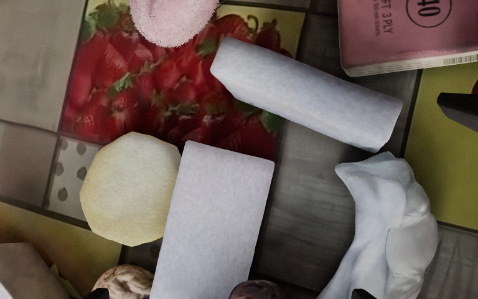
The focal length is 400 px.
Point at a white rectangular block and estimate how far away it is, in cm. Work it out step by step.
Pixel: (210, 250)
Edge pixels: (167, 219), (256, 240)
Apparent size = √((256 - 167)² + (240 - 219)²) = 91 px
True size ≈ 5.0 cm
Distance from the camera = focal length × true size / apparent size = 400 × 5.0 / 91 = 22.0 cm
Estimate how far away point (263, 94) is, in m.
0.191
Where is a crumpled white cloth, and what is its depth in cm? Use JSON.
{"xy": [397, 233], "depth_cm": 18.5}
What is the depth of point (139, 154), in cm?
23.8
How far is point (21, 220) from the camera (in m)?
0.283
